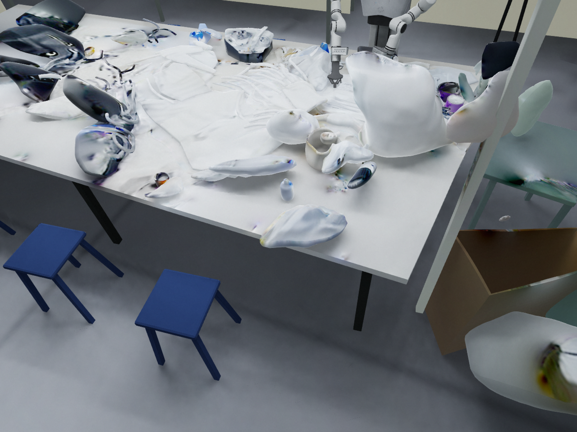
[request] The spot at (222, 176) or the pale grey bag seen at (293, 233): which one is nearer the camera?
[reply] the pale grey bag seen at (293, 233)
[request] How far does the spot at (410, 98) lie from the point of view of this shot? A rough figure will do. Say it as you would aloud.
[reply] one hundred fifty centimetres
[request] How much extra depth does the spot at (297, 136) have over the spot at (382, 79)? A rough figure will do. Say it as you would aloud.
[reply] thirty-four centimetres
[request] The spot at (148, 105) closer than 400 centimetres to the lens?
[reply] yes
